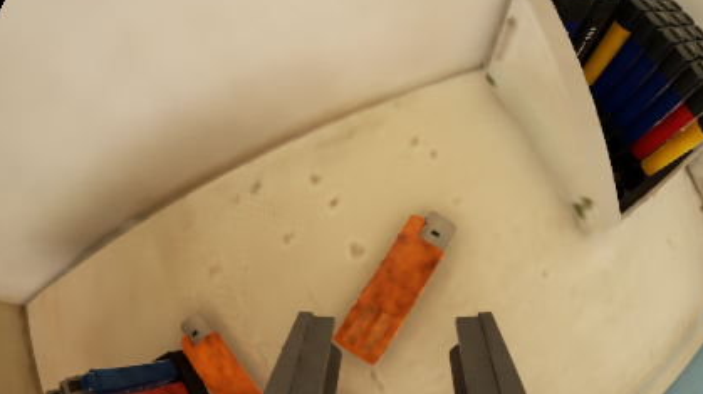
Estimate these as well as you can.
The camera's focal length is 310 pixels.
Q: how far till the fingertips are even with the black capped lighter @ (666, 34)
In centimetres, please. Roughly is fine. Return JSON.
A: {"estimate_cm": 5}
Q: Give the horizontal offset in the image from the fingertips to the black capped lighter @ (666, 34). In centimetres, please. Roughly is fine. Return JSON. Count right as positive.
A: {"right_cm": 14}
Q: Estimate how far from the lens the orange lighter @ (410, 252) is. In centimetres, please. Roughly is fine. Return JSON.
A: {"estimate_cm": 14}
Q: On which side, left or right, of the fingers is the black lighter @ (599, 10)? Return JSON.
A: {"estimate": "right"}
